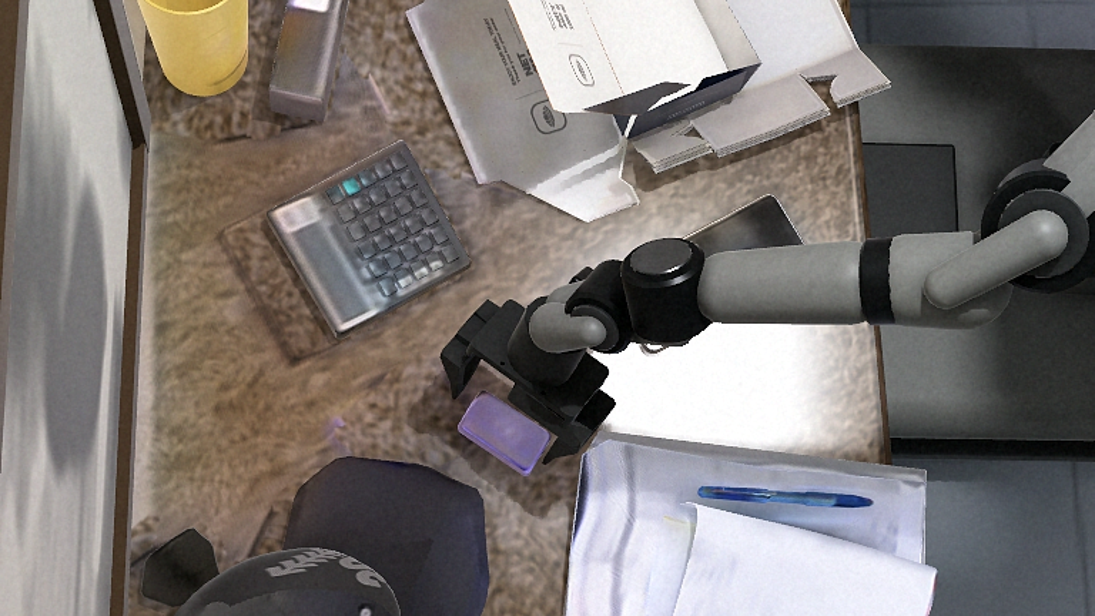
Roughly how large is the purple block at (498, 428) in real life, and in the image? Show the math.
Physical size: about 7.2 cm
Endpoints: (467, 408), (540, 456)
Size in pixels = sqrt((540 - 467)^2 + (456 - 408)^2) = 87 px
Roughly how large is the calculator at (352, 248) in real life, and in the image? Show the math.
Physical size: about 13.7 cm
Endpoints: (300, 278), (438, 201)
Size in pixels = sqrt((438 - 300)^2 + (278 - 201)^2) = 158 px
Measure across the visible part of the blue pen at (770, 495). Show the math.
Physical size: about 14.8 cm
Endpoints: (697, 491), (873, 502)
Size in pixels = sqrt((873 - 697)^2 + (502 - 491)^2) = 176 px
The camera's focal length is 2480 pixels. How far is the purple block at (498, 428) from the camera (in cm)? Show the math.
Distance from the camera = focal length * physical size / size in pixels = 2480 * 7.2 / 87 = 205.2 cm
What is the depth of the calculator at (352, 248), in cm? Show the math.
Distance from the camera = focal length * physical size / size in pixels = 2480 * 13.7 / 158 = 215.0 cm
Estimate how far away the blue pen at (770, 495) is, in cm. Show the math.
Distance from the camera = focal length * physical size / size in pixels = 2480 * 14.8 / 176 = 208.5 cm
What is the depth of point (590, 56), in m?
2.085
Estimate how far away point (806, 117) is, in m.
2.147
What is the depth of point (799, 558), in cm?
203.1
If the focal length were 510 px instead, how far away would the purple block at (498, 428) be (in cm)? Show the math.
Distance from the camera = focal length * physical size / size in pixels = 510 * 7.2 / 87 = 42.2 cm
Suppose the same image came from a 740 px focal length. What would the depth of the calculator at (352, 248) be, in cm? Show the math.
Distance from the camera = focal length * physical size / size in pixels = 740 * 13.7 / 158 = 64.2 cm
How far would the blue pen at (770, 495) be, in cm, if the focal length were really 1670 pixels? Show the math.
Distance from the camera = focal length * physical size / size in pixels = 1670 * 14.8 / 176 = 140.4 cm
